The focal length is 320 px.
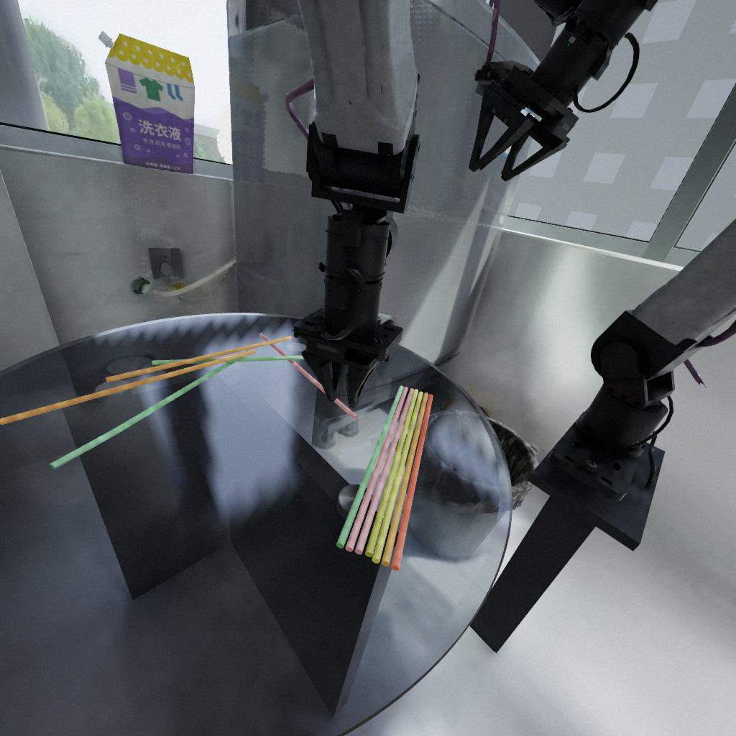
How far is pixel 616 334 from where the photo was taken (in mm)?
340

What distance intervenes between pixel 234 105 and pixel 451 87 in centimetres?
58.2

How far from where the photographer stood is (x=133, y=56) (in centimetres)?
80.7

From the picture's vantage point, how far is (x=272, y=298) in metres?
0.94

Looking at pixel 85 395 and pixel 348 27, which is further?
pixel 85 395

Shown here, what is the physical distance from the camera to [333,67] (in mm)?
172

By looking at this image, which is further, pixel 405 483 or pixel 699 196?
pixel 699 196

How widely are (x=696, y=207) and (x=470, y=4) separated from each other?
702 mm

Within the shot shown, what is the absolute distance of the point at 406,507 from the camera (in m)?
0.29

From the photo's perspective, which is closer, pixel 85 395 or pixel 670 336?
pixel 670 336

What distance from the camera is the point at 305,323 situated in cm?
33.5

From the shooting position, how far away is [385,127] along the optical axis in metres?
0.20

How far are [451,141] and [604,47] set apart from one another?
341 millimetres

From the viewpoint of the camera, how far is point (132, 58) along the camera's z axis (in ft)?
2.65

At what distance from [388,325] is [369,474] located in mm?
157

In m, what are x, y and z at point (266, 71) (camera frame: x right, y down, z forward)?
(-0.225, -0.656, 0.716)

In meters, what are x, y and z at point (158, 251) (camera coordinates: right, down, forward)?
(-0.637, -0.353, 0.982)
